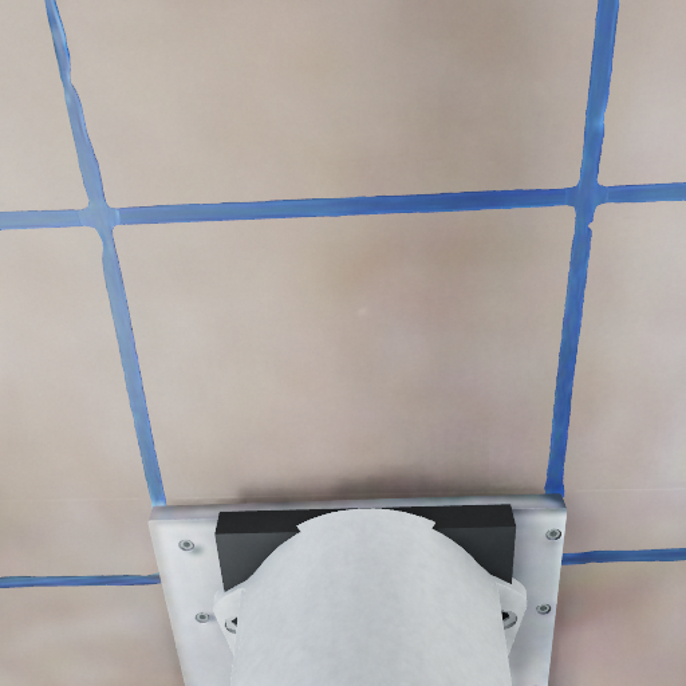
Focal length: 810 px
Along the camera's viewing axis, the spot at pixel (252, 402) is 0.46 meters out.
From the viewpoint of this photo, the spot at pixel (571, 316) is 0.43 meters away.
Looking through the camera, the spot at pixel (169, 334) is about 0.43 meters away.
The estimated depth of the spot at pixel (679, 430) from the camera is 0.46 meters.
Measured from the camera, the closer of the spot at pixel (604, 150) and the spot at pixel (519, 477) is the spot at pixel (604, 150).
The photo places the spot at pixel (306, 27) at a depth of 0.36 meters.
